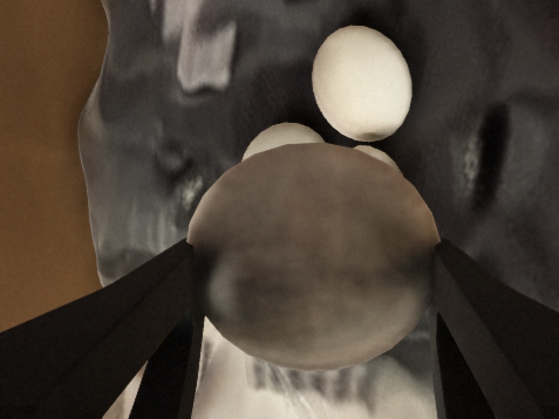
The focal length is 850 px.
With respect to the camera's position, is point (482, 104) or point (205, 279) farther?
point (482, 104)

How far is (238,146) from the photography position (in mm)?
389

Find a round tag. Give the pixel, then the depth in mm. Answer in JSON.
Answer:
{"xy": [268, 248], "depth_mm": 140}

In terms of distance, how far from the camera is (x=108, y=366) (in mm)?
103

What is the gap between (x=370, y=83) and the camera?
0.312m

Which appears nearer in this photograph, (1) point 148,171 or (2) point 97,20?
(1) point 148,171

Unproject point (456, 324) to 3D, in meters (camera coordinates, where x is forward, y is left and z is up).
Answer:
(0.122, -0.026, -0.017)

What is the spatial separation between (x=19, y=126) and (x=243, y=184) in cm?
37.5

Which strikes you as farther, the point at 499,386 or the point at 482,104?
the point at 482,104

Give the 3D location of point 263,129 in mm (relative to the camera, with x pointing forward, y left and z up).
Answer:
(379, 7, 36)

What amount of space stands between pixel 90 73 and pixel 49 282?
129 mm

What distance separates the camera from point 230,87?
0.396 metres

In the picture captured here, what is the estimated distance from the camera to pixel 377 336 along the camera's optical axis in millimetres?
149

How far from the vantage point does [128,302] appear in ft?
0.376

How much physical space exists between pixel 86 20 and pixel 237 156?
0.538 feet

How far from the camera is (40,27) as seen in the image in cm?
48.0

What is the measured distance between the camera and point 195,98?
0.411m

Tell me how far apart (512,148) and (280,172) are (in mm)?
164
